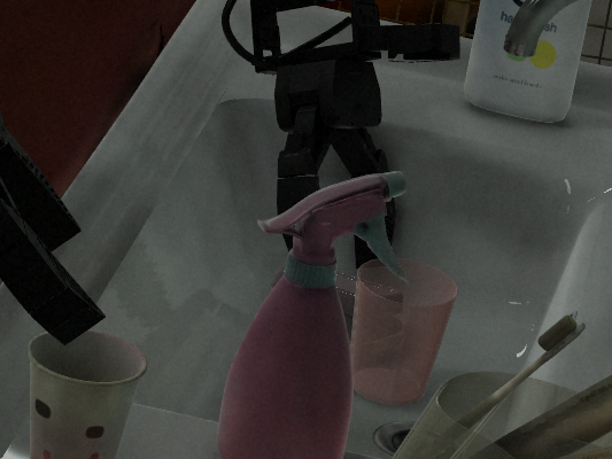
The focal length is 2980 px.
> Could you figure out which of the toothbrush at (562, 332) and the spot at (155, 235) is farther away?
The spot at (155, 235).
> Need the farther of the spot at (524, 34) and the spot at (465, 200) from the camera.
The spot at (465, 200).
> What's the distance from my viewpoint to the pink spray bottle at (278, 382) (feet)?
6.1ft.
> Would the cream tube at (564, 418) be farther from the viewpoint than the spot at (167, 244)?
No.
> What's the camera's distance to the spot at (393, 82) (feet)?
8.5ft.
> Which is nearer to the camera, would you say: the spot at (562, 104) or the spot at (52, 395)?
The spot at (52, 395).
